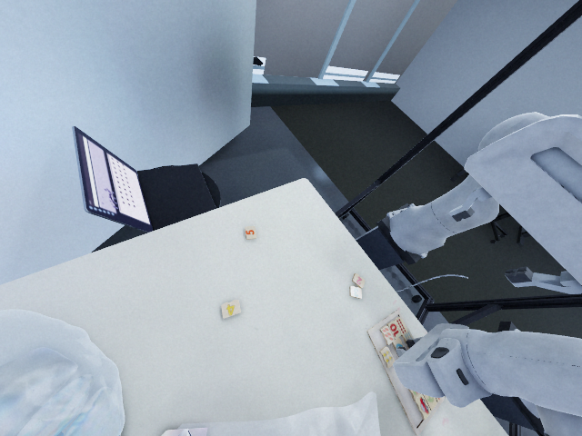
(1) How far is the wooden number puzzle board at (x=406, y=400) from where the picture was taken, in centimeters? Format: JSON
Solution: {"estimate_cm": 39}
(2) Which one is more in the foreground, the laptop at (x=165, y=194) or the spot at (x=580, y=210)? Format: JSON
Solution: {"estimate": "spot at (x=580, y=210)"}
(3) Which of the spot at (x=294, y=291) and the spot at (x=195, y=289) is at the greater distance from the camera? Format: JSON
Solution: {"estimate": "spot at (x=294, y=291)"}
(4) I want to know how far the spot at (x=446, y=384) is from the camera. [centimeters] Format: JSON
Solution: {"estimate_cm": 28}
